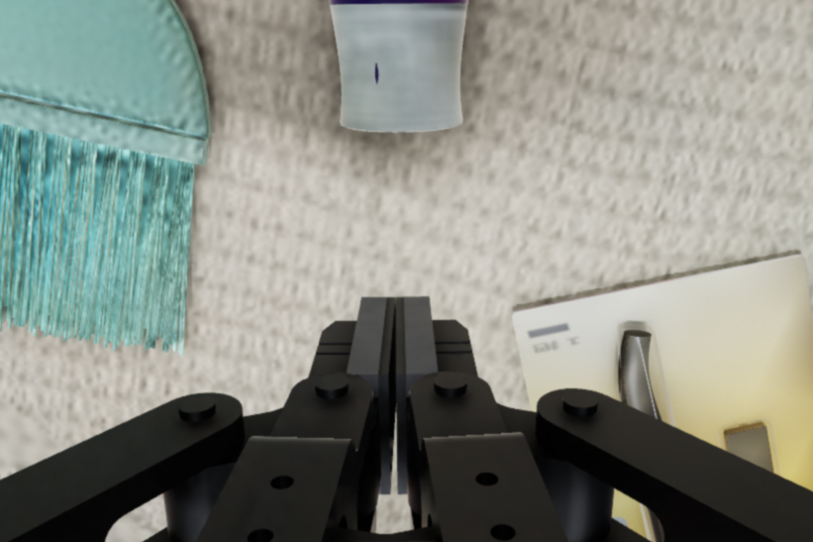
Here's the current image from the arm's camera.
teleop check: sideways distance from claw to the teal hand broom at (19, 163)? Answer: Left: 4.1 in.
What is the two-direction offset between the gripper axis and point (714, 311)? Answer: Right: 3.8 in, down: 0.9 in.
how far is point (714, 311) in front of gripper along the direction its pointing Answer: About 3.0 in.
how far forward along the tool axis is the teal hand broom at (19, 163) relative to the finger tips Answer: About 3.0 in.
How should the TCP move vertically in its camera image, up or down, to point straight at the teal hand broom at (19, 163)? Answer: Up.
